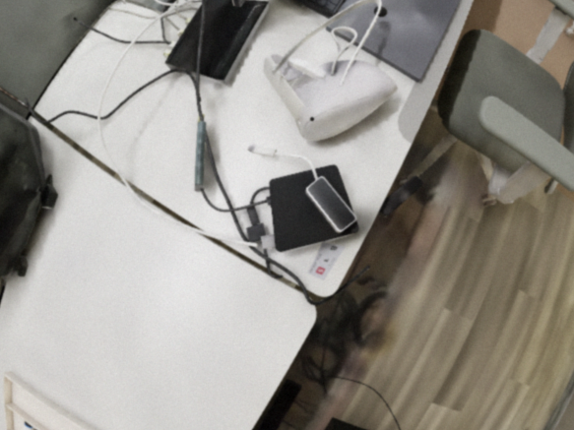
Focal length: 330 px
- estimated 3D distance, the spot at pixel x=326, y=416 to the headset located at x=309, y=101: 118.6 cm
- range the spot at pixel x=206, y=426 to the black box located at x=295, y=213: 40.2 cm
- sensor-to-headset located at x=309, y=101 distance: 46.7 cm
